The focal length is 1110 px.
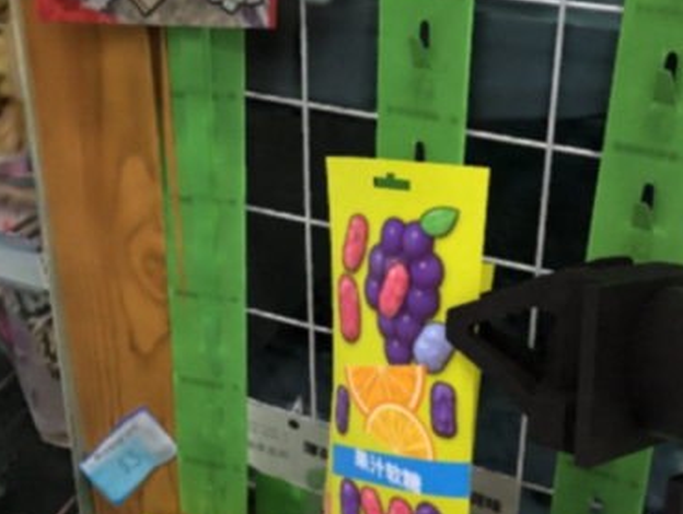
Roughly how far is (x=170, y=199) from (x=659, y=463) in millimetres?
327

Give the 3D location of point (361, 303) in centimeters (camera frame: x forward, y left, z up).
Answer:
(54.1, -1.0, -2.2)

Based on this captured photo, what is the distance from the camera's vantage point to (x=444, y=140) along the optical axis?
0.546 metres

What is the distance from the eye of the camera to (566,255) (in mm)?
871

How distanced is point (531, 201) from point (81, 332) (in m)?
0.419

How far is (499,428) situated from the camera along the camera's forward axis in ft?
2.291

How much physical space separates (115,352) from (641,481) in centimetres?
31.4

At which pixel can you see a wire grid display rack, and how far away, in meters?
(207, 203), 0.597 meters

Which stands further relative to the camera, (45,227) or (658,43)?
(45,227)

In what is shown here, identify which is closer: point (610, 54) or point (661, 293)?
point (661, 293)

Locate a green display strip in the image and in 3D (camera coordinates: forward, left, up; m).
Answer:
(227, 450), at (0.687, 0.071, -0.119)

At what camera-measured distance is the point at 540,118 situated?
0.529 metres

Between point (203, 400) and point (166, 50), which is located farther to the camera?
point (203, 400)

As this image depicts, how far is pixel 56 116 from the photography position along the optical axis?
2.004 feet

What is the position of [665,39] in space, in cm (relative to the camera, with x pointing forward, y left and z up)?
(47.8, -13.6, 9.2)

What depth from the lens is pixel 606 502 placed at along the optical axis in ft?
1.993

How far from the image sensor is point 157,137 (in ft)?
1.931

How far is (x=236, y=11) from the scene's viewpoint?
0.507 meters

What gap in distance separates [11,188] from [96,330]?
25.1 centimetres
